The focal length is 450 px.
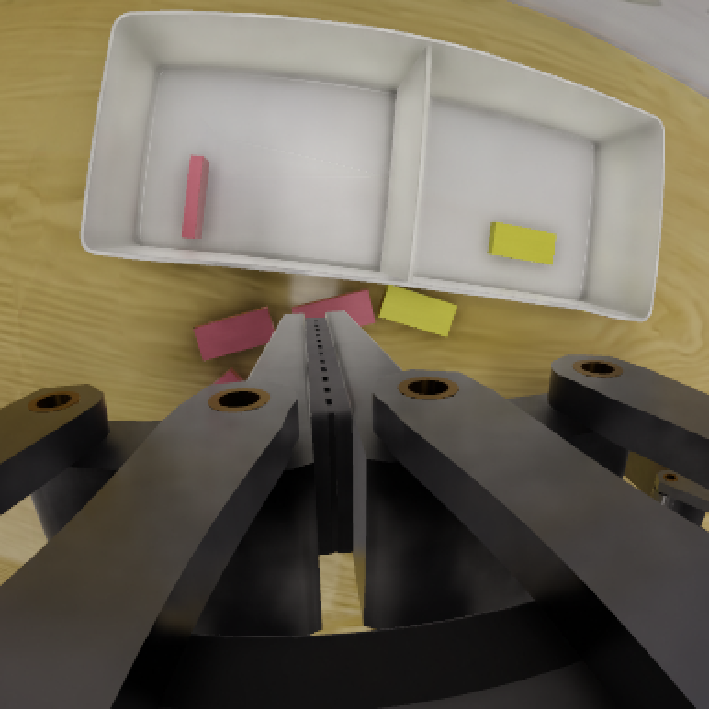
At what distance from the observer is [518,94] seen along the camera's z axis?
212 mm

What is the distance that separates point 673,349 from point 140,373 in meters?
0.40

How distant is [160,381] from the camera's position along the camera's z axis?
0.860ft

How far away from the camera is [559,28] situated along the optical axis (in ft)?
0.79

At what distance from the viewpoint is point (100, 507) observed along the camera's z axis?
0.02m

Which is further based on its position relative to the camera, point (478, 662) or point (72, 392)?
point (72, 392)

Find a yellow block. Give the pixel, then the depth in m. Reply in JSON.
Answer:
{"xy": [518, 245], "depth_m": 0.263}

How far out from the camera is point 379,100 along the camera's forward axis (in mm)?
237

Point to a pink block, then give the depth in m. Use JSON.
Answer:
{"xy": [258, 329], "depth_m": 0.256}

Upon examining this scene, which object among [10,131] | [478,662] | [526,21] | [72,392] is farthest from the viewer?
[526,21]

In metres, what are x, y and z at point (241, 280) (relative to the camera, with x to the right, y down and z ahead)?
(-0.065, -0.043, 0.255)

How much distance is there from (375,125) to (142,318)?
0.18 meters

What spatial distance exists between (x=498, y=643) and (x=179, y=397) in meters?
0.27

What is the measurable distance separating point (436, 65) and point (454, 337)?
0.16 metres

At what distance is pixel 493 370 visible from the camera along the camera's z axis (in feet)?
0.96

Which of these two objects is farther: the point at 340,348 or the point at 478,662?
the point at 340,348

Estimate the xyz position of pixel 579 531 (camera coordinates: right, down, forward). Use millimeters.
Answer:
(12, 10, 22)

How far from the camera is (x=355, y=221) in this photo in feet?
0.83

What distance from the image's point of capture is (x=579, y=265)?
281 millimetres
